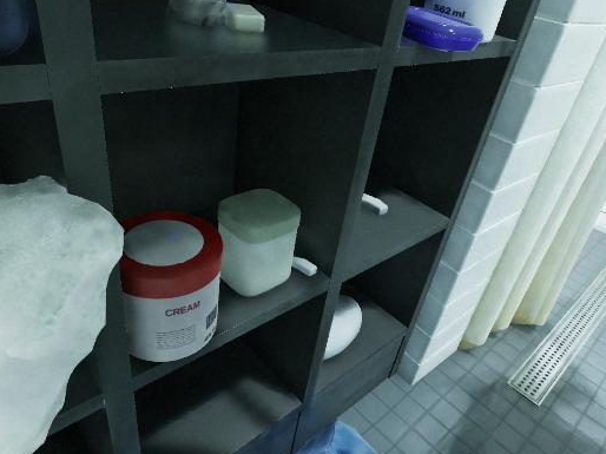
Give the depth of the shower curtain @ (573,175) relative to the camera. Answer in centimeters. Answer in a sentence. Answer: From the lens, the shower curtain @ (573,175) is about 77.4 centimeters away.
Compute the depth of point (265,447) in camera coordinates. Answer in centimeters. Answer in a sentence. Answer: From where the picture was taken, point (265,447) is about 63.5 centimeters away.
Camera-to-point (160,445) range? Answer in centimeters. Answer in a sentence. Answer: From where the picture was taken, point (160,445) is about 56.4 centimeters away.
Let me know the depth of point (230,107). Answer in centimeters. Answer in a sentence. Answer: Point (230,107) is at a depth of 54.4 centimeters.
